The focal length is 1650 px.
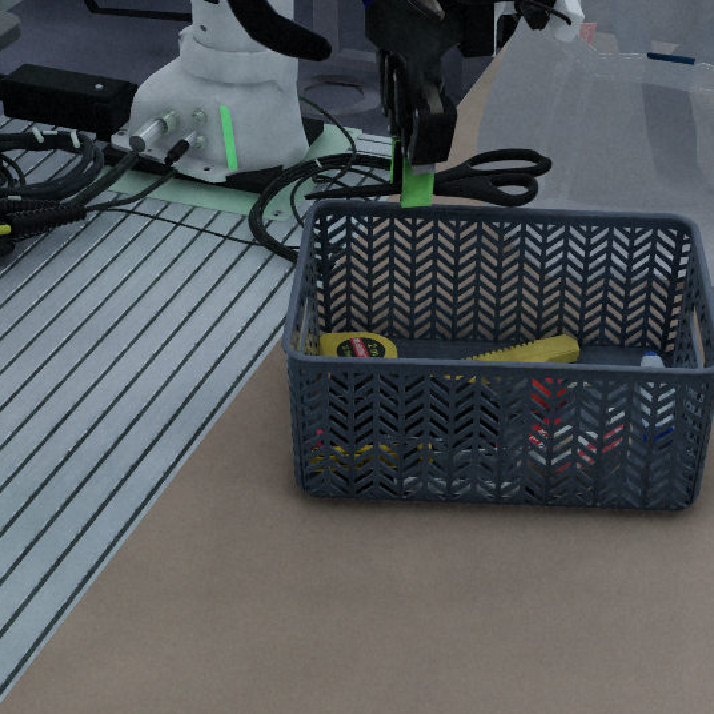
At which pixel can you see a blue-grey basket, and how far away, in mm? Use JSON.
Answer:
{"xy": [646, 472], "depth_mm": 1131}

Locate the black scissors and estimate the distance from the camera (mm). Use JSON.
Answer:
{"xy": [457, 180], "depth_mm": 1226}

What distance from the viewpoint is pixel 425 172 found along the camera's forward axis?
1192 millimetres

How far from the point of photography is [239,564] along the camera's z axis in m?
1.112

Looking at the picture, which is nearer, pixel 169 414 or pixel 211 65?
pixel 169 414

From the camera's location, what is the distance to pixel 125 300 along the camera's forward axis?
64.19 inches

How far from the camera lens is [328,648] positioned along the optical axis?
1.046m

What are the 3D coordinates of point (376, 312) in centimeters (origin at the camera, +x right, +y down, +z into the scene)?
(1.6, -3.6, 131.6)

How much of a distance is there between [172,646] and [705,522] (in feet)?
1.236

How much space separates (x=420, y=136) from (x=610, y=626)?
14.00 inches

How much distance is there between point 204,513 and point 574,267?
0.352 meters

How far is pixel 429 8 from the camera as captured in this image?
1069 millimetres

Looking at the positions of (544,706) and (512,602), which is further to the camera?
(512,602)

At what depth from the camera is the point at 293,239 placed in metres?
1.730

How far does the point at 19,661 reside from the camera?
3.995 feet

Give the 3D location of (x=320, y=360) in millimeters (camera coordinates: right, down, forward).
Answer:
(-24, 2, 1087)

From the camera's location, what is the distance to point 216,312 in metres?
1.611

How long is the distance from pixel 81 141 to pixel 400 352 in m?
0.627

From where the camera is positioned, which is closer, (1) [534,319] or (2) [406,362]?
(2) [406,362]
